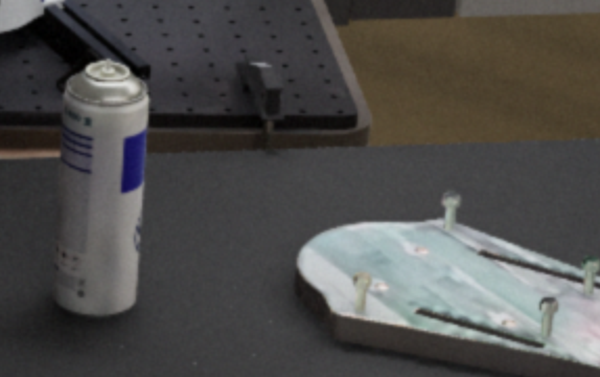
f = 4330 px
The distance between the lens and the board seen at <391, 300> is 10.2 ft.
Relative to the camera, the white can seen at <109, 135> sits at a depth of 10.0 ft.
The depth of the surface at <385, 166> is 11.1 ft.
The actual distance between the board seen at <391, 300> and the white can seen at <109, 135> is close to 0.8 ft.
